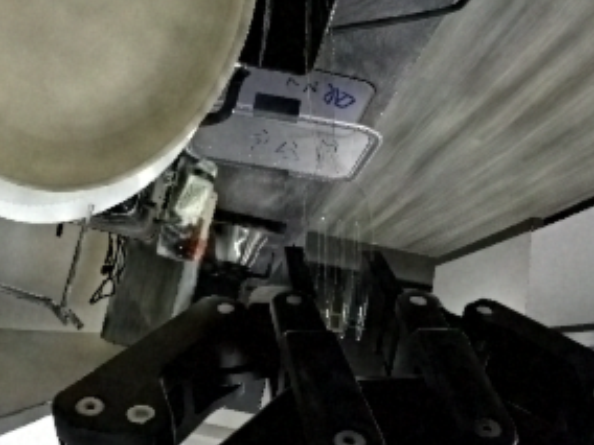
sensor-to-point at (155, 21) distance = 21.0 cm
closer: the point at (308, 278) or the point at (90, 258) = the point at (308, 278)
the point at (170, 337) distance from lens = 10.5 cm
